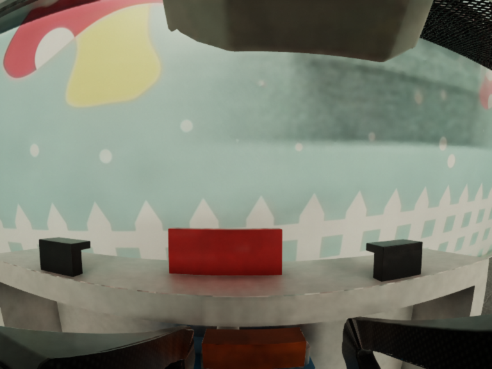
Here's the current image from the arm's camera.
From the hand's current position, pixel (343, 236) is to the right.
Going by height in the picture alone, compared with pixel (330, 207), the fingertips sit lower.
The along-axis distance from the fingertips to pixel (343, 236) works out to 20.7 cm.
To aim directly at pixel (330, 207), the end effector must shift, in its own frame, up.
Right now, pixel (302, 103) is 22.0 cm from the gripper tips.
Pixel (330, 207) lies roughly 21.7 cm from the fingertips.
